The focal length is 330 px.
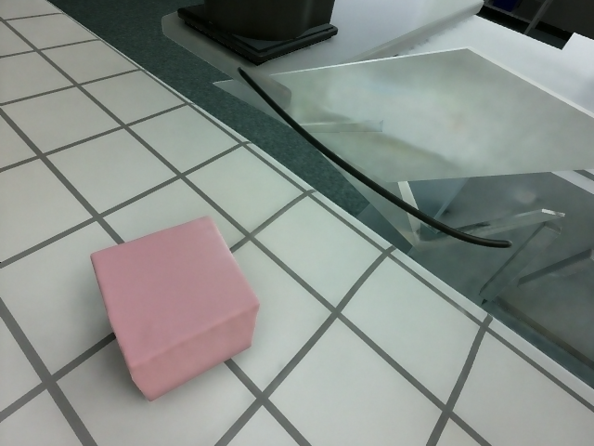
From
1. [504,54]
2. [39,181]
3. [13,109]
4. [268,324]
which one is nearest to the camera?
[268,324]

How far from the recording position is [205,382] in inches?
4.01

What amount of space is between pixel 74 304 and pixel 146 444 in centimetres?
5.1

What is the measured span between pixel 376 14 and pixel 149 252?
0.333m

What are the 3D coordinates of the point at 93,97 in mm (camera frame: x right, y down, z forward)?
(-114, -70, 182)

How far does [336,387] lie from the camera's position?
0.108 m

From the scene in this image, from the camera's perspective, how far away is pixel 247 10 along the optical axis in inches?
7.89

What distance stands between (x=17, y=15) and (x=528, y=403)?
1.187 feet

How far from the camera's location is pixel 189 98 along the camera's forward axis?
4.898 ft

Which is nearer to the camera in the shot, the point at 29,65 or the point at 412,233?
the point at 29,65

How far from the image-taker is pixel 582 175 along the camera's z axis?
23.8 cm

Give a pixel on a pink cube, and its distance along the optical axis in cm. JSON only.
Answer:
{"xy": [158, 312], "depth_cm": 8.0}

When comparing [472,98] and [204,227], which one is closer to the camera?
[204,227]

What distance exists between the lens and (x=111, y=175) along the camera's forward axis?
0.148 m

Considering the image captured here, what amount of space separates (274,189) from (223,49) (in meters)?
0.122

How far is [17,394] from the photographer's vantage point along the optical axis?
0.091 m

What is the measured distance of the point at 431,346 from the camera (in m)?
0.122

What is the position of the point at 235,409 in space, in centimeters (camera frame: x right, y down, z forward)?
(-1.9, 5.6, 9.9)
